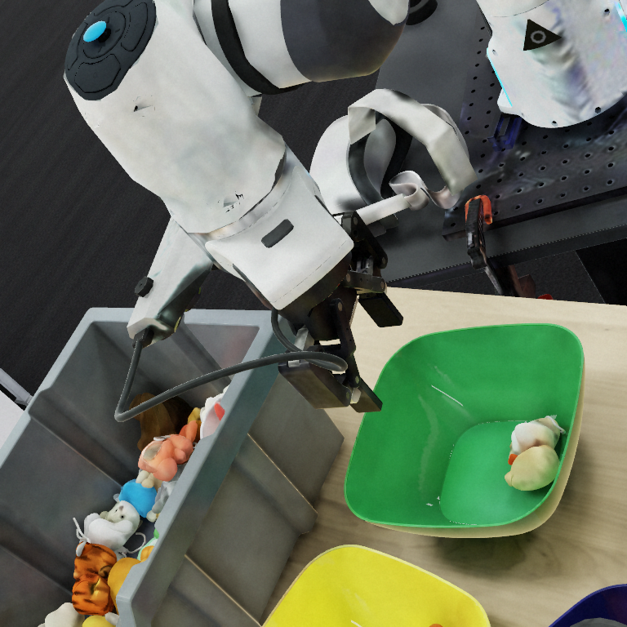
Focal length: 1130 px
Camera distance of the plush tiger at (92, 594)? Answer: Roughly 1.059 m from the viewpoint.
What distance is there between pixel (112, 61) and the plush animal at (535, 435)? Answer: It comes to 0.486 m.
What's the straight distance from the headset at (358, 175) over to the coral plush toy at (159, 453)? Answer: Just about 0.390 m.
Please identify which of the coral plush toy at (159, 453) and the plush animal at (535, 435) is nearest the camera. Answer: The plush animal, by the look of it.
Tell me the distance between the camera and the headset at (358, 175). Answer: 1.271 m, roughly.
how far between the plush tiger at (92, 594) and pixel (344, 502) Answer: The distance is about 0.251 m.
